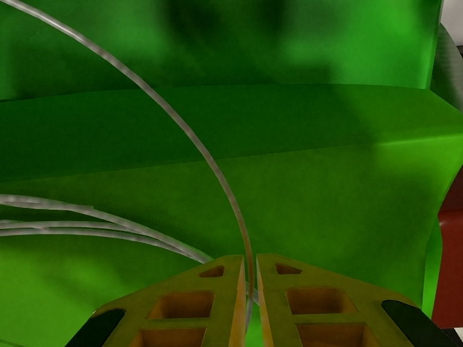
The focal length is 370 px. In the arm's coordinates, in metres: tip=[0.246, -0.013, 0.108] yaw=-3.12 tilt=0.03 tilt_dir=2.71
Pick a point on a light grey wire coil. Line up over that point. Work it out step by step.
Light grey wire coil: at (49, 203)
Where the gripper would land: (245, 193)
Offset right in the picture ≈ -0.063 m
Offset up in the picture ≈ 0.008 m (measured in the arm's xy plane; from this camera angle, the point appears below the landing spot)
Picture right, in the arm's axes = (cos(yaw), sin(yaw)) = (cos(-3.12), sin(-3.12)) = (-1.000, -0.022)
Picture up, in the arm's axes = (-sin(yaw), cos(yaw)) = (0.022, -1.000)
Move = offset right * picture right + offset up * picture up = -0.063 * (-1.000, -0.022) + 0.008 * (0.022, -1.000) = (0.063, -0.007) m
Goal = tip + move = (0.246, -0.013) + (0.063, -0.007) = (0.309, -0.020) m
Length of the move = sqrt(0.063^2 + (-0.007)^2) = 0.063 m
Lined up before moving (within 0.02 m)? 0.063 >= 0.02, so no
